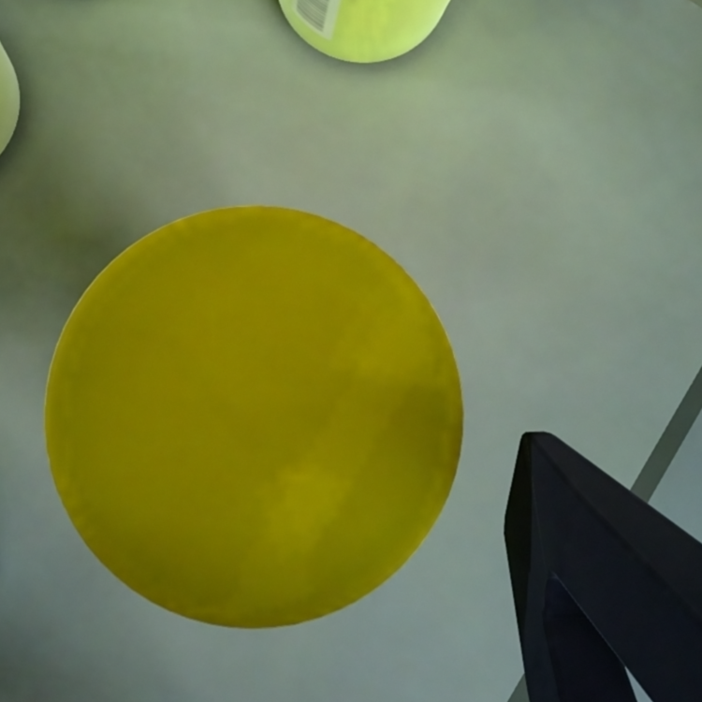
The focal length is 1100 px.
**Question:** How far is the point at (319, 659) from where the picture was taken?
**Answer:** About 29.1cm

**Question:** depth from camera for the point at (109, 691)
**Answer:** About 28.5cm

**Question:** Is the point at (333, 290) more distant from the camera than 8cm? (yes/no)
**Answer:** Yes

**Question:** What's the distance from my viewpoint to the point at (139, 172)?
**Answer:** About 29.6cm

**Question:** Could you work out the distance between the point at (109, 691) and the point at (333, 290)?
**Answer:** About 20.9cm

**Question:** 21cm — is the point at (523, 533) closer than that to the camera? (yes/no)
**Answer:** Yes

